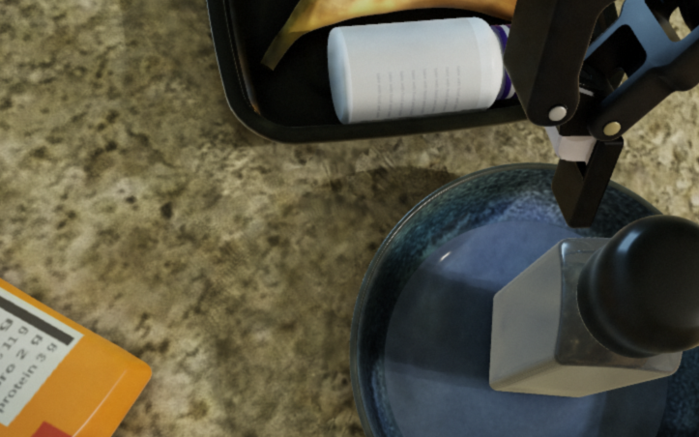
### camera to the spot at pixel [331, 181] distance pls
Depth: 0.480 m.

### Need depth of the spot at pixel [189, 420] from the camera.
That's 0.437 m.

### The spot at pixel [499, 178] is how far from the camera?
The depth is 0.437 m.

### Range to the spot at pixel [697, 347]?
0.437 m, roughly.

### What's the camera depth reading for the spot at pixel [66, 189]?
Looks like 0.464 m.

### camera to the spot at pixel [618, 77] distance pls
The spot at pixel [618, 77] sits about 0.469 m away.

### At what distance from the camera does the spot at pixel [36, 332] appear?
Around 0.421 m.

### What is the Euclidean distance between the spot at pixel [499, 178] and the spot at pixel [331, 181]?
About 0.095 m, straight-line.

